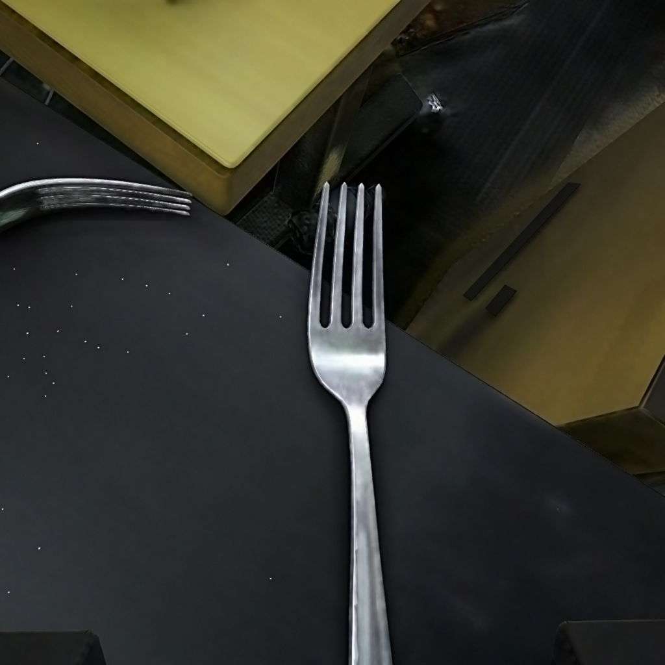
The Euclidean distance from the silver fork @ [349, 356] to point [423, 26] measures 1.075 metres.
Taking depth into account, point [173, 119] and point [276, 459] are 0.108 metres apart.
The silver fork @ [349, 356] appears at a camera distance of 0.234 metres.
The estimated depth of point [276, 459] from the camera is 0.221 metres.
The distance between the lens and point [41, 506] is 0.205 metres.
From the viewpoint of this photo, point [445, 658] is 0.209 metres away.
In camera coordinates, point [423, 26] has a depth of 1.180 metres.
